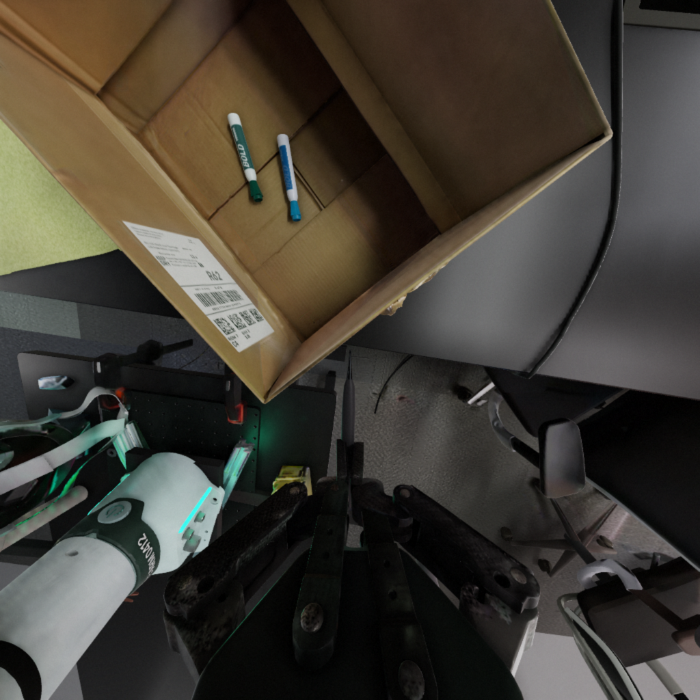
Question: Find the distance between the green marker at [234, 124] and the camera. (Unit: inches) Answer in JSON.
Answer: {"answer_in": 14.8}

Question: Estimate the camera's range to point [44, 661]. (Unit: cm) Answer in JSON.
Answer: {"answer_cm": 21.7}

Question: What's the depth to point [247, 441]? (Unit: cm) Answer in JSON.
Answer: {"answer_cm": 46.8}

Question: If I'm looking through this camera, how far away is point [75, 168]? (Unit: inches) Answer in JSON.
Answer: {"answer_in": 8.1}

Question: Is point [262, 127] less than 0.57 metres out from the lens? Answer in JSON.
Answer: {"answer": true}

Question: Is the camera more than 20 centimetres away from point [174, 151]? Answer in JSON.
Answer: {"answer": true}

